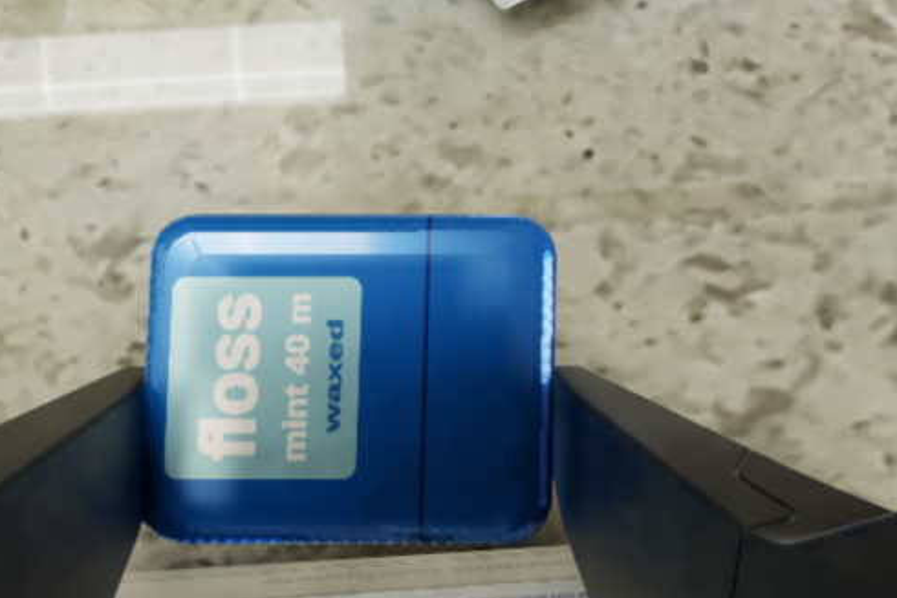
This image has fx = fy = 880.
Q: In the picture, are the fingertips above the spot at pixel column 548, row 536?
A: Yes.
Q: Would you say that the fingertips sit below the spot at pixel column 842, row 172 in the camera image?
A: Yes.
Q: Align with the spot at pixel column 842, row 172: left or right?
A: Right.
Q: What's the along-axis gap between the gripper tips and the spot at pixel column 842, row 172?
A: Roughly 0.075 m.
